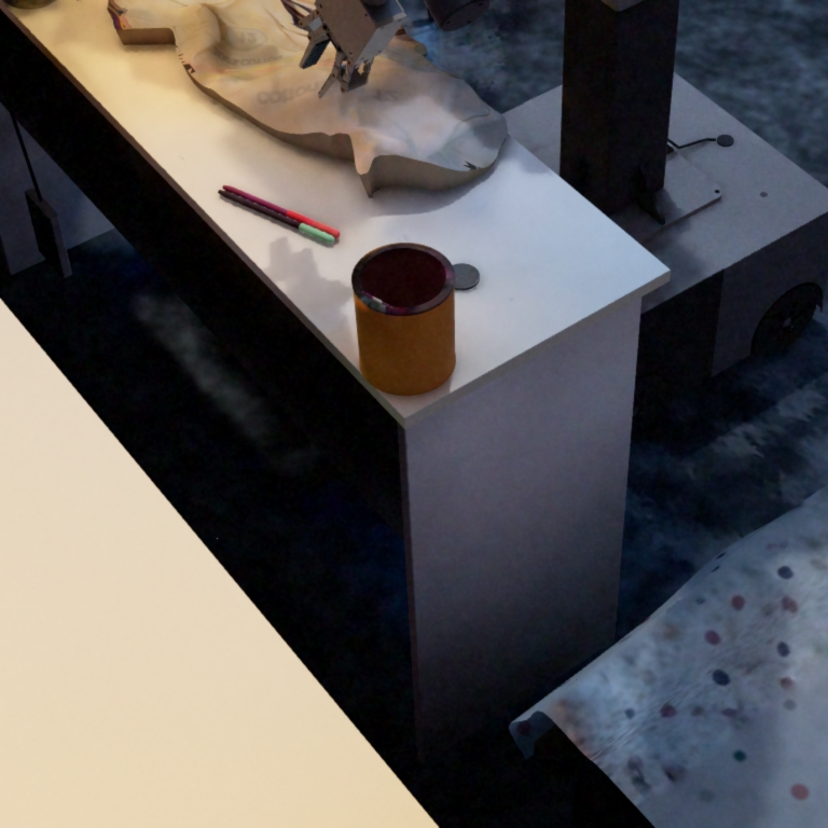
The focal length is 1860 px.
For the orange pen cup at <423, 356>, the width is 10cm.
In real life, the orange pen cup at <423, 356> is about 16cm long.
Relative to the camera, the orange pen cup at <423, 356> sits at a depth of 197cm.
